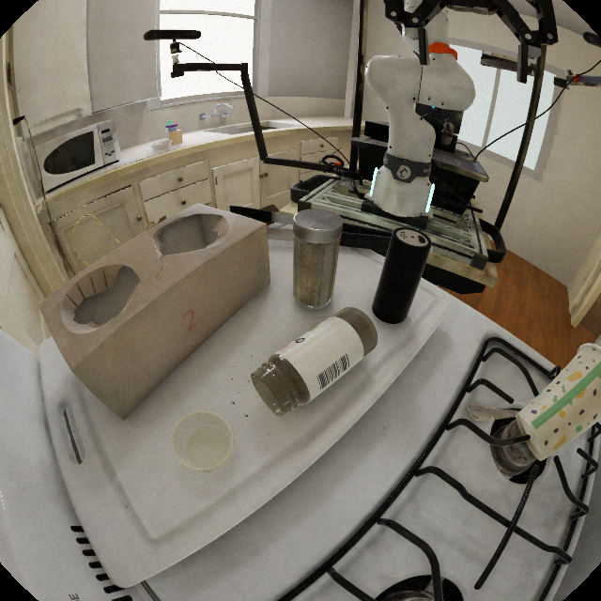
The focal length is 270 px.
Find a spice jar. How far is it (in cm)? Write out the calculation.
Location: (336, 338)
Endpoints: (262, 399), (369, 319)
Apparent span = sqrt((369 - 262)**2 + (399 - 319)**2) = 134 px
True span ~ 10.6 cm
Distance = focal length * true span / apparent span = 270 * 10.6 / 134 = 21.4 cm
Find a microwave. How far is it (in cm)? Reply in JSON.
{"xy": [81, 161], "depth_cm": 96.1}
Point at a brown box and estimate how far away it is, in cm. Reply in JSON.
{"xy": [164, 274], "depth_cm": 20.0}
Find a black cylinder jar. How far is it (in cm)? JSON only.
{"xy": [407, 239], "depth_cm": 22.1}
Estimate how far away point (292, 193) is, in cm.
74.7
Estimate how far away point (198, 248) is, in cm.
33.3
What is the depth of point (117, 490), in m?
0.140
